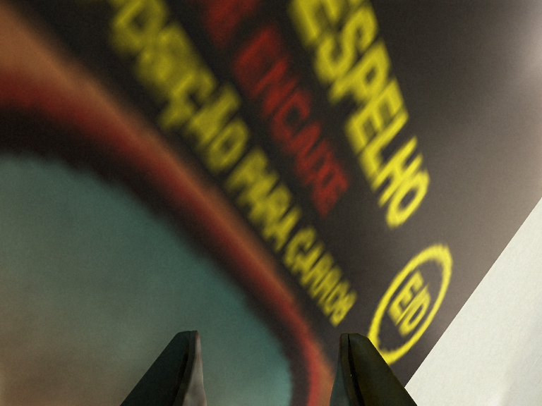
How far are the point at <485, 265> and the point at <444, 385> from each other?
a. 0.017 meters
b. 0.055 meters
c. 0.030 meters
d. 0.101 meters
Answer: d
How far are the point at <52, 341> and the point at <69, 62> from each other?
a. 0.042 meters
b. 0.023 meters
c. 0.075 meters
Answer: a
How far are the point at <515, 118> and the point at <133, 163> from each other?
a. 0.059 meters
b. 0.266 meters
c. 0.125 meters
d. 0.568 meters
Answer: c
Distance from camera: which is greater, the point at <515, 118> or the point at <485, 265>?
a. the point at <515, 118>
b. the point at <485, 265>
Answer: b
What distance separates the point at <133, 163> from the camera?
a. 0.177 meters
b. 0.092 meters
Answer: b
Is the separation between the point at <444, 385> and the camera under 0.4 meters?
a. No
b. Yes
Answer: b
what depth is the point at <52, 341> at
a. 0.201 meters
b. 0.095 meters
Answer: b
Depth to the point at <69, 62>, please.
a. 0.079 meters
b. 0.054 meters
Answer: a
